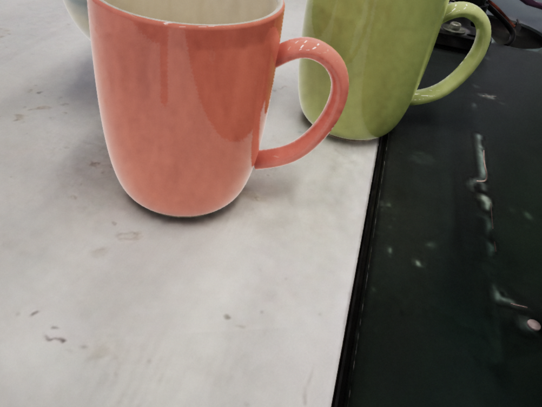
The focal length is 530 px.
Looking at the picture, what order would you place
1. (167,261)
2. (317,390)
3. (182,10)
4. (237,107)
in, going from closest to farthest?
(317,390), (237,107), (167,261), (182,10)

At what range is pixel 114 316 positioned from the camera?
0.21 meters

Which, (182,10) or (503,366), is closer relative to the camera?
(503,366)

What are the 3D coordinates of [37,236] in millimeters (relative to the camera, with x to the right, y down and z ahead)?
(-108, 15, 243)

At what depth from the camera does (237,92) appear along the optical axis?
0.707ft

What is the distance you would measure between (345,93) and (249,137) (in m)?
0.05

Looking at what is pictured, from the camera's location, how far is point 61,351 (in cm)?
19.8

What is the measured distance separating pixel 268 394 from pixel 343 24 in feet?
0.65

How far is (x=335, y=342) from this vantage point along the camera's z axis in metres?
0.22

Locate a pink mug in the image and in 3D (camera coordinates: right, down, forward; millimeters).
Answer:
(199, 155), at (-31, -21, 228)

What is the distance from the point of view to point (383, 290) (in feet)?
0.78

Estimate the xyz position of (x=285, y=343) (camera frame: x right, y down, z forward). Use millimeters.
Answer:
(6, 57, 214)

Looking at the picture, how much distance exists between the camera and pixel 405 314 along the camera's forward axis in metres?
0.23

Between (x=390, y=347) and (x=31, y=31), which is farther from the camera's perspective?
(x=31, y=31)

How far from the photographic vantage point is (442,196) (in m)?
0.30

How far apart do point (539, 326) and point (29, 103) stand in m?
0.31

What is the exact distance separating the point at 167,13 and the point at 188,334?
158mm

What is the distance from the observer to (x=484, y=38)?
0.32 metres
